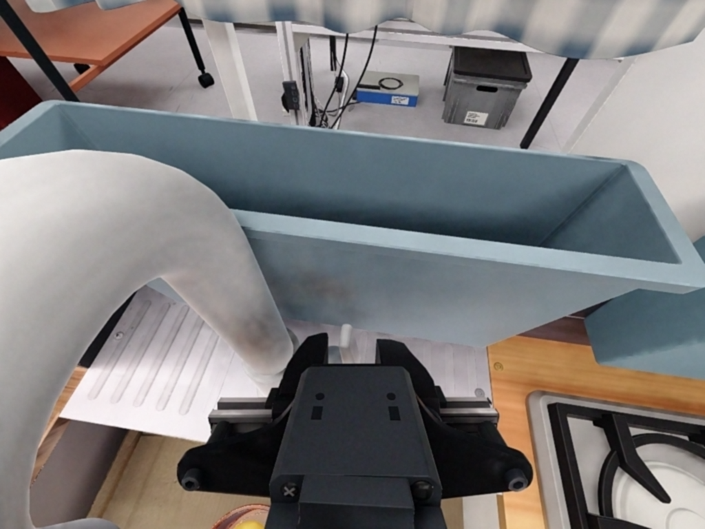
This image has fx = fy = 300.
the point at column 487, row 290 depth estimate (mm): 122
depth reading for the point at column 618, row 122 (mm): 107
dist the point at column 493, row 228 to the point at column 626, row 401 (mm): 205
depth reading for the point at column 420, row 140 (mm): 122
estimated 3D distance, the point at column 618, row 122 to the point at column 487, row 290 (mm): 75
